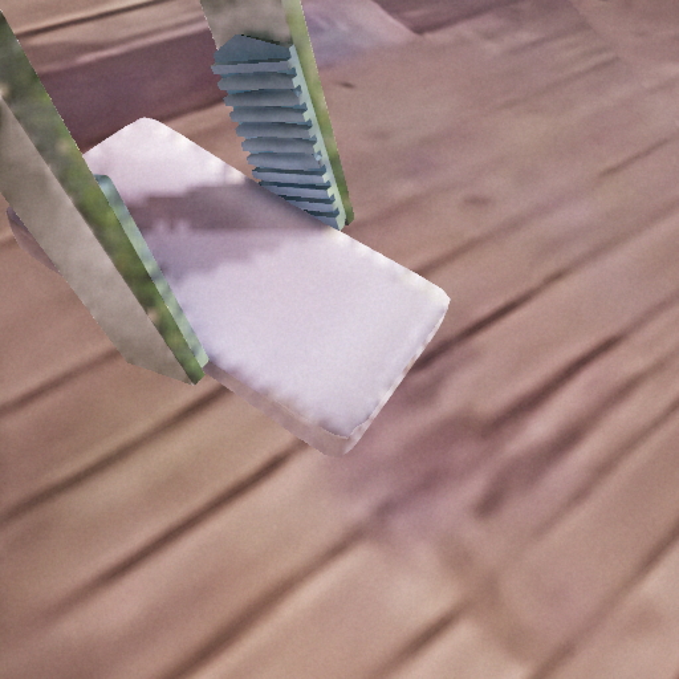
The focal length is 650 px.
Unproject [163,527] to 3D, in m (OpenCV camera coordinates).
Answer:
(-0.050, 0.053, 0.184)

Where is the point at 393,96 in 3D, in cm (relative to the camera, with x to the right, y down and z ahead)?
(2.6, -11.8, 31.4)

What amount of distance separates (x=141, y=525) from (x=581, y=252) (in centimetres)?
20.0

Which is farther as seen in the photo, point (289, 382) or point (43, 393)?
point (43, 393)

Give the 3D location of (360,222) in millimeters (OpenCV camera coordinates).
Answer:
(8, -47, 263)

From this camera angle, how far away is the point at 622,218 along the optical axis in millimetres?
287

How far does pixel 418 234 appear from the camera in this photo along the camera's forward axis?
0.26 m

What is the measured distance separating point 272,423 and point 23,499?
0.07 m

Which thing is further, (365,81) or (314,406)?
(365,81)

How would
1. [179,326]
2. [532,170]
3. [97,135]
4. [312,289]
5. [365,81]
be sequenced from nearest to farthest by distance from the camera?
[179,326]
[312,289]
[97,135]
[532,170]
[365,81]

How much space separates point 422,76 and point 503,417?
0.19 metres

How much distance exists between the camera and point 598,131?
1.053 ft

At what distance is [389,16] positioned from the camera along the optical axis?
13.98 inches

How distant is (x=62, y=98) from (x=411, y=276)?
20.2cm

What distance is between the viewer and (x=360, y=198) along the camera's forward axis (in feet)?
0.89

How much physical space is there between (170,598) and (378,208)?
167 millimetres

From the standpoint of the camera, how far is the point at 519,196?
11.23 inches

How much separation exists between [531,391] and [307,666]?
116mm

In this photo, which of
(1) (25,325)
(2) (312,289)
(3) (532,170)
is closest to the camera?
(2) (312,289)

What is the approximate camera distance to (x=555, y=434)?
0.718 feet

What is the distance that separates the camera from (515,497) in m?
0.20

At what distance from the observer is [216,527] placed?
7.32 inches
